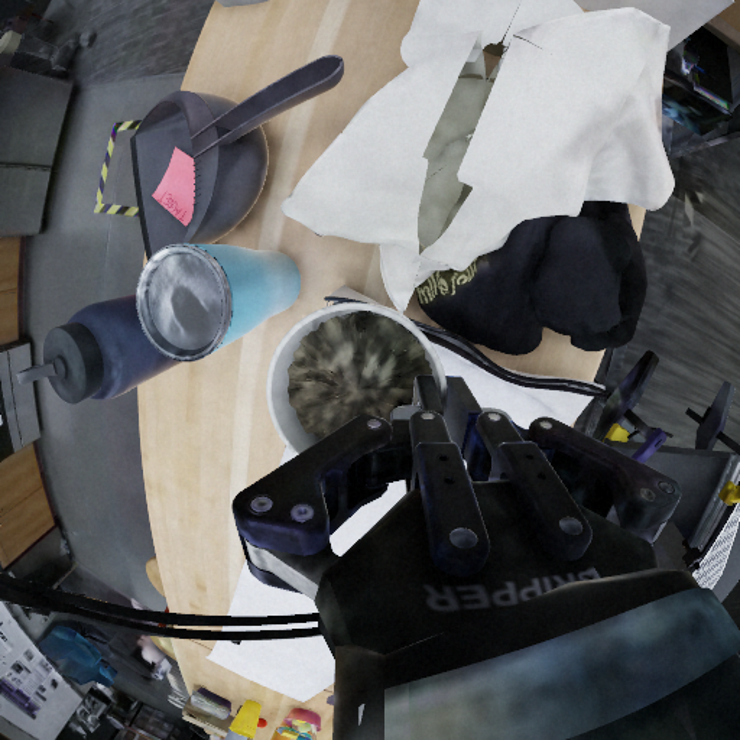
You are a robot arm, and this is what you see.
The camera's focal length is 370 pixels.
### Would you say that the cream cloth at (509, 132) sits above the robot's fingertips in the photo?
Yes.

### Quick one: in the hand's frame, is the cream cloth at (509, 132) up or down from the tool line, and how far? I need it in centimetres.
13.9 cm up.

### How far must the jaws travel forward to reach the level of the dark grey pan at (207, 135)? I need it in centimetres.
Approximately 19.7 cm.

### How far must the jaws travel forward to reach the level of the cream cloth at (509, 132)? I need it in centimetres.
Approximately 7.0 cm.

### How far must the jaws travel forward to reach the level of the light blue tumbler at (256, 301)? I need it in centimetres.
Approximately 12.5 cm.

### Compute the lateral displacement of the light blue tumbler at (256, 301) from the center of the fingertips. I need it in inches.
4.7 in to the left.

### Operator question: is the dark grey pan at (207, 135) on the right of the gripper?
No.

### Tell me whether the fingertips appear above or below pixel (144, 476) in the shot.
Above.

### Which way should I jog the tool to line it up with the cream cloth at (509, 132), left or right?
Right.

